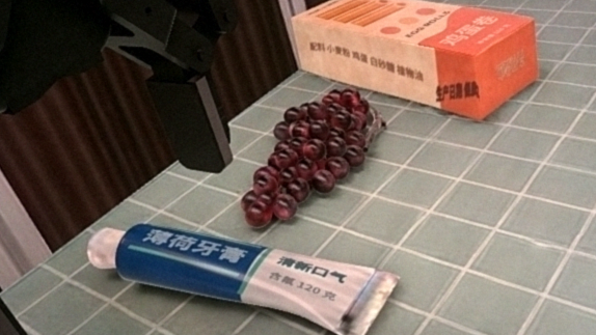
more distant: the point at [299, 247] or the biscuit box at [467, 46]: The biscuit box at [467, 46].
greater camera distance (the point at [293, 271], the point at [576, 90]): The point at [576, 90].
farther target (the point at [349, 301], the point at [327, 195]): The point at [327, 195].
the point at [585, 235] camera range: 33.6 centimetres.
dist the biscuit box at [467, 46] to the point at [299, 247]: 20.1 centimetres.
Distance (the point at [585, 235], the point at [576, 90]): 18.0 centimetres.
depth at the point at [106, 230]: 40.9 centimetres.
